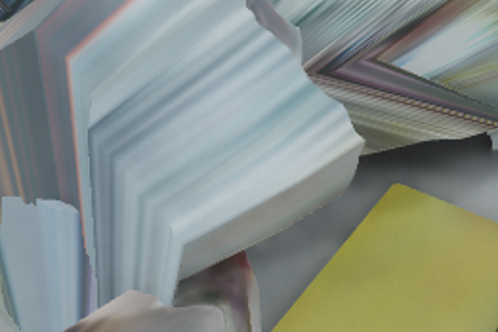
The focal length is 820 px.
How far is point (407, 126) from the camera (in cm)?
32.1
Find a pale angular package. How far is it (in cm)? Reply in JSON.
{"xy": [117, 189], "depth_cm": 22.7}
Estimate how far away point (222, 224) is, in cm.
21.7
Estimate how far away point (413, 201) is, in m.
0.353
